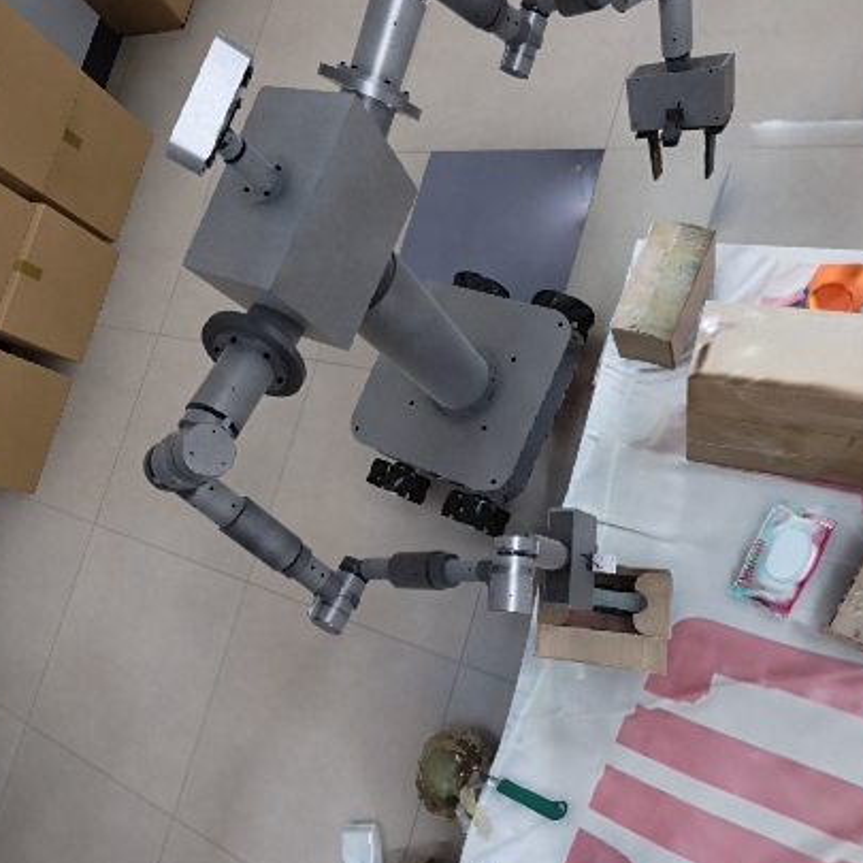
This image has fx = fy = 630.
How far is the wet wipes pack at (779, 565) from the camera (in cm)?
104.0
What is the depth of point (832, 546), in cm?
105.7
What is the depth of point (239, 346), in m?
0.92
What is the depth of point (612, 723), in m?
1.14
